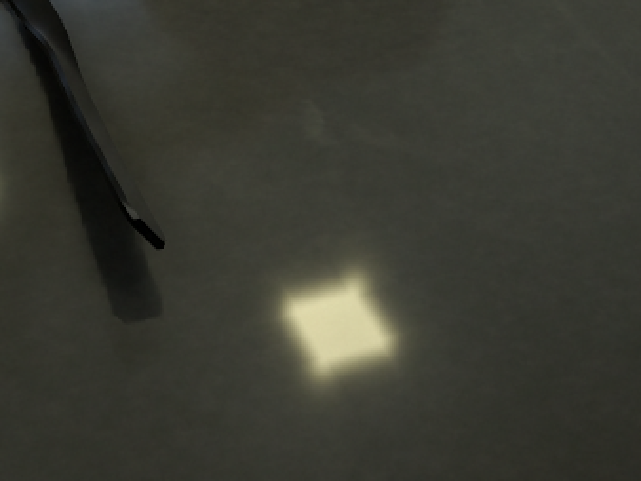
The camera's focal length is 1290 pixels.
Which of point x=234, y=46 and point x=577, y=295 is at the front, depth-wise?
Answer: point x=577, y=295
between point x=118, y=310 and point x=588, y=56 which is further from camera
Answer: point x=588, y=56
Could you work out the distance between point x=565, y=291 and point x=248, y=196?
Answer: 9.8 cm
